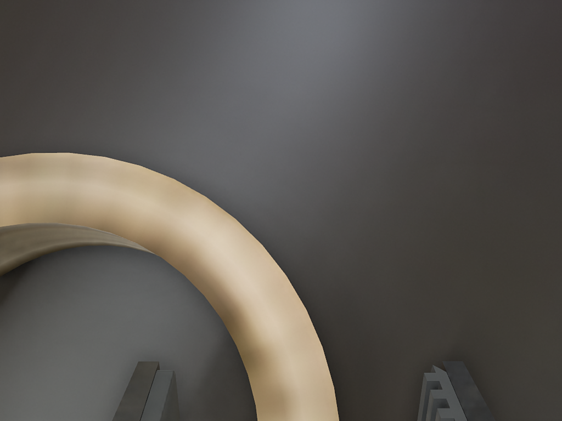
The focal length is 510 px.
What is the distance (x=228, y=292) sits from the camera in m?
0.087

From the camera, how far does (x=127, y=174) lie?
92 millimetres

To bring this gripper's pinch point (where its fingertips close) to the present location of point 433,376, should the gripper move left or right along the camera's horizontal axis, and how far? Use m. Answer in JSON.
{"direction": "right", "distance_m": 0.022}

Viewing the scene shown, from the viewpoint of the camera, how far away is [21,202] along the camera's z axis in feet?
0.298

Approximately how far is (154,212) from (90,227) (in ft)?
0.038

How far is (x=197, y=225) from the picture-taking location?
9.0 cm

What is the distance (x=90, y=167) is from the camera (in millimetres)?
92

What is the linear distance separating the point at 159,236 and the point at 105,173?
15 millimetres

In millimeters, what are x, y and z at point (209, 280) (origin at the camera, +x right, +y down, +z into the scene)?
(-12, 12, 88)

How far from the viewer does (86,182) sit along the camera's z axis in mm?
92

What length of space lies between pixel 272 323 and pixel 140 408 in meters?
0.024

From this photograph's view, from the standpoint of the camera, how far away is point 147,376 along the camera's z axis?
8.6 cm

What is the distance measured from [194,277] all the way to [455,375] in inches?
1.85

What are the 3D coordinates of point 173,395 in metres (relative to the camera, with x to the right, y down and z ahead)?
(-0.018, 0.031, 0.087)

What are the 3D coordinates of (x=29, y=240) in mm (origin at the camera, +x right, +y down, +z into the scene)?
(-50, 6, 103)

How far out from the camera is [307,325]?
8.6cm

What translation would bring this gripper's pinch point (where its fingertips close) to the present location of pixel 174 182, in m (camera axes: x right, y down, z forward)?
(-0.022, -0.037, 0.001)

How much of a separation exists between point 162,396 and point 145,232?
2.8cm

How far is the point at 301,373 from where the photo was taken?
0.085 meters

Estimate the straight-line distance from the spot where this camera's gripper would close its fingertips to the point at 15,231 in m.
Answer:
0.060
